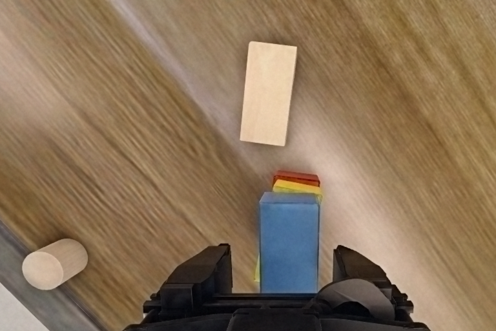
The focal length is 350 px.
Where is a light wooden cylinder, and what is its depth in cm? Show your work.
Position in the image: (67, 253)
Edge pixels: (46, 246), (64, 281)
Apparent size = √((64 − 46)² + (281 − 246)²) = 39 px
True size ≈ 2.9 cm
Distance = focal length × true size / apparent size = 350 × 2.9 / 39 = 26.0 cm
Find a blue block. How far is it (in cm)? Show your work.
Position in the image: (280, 263)
Edge pixels: (258, 242), (319, 242)
Apparent size = 319 − 258 = 61 px
True size ≈ 3.0 cm
Distance = focal length × true size / apparent size = 350 × 3.0 / 61 = 17.2 cm
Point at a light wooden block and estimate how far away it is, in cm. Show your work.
Position in the image: (260, 116)
Edge pixels: (261, 143), (273, 44)
Apparent size = √((273 − 261)² + (143 − 44)²) = 100 px
True size ≈ 6.0 cm
Distance = focal length × true size / apparent size = 350 × 6.0 / 100 = 21.0 cm
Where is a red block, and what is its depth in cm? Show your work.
Position in the image: (294, 178)
Edge pixels: (273, 178), (319, 178)
Apparent size = 319 − 273 = 46 px
True size ≈ 3.1 cm
Distance = focal length × true size / apparent size = 350 × 3.1 / 46 = 23.6 cm
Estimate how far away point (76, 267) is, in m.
0.260
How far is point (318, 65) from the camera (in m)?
0.241
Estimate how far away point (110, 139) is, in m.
0.254
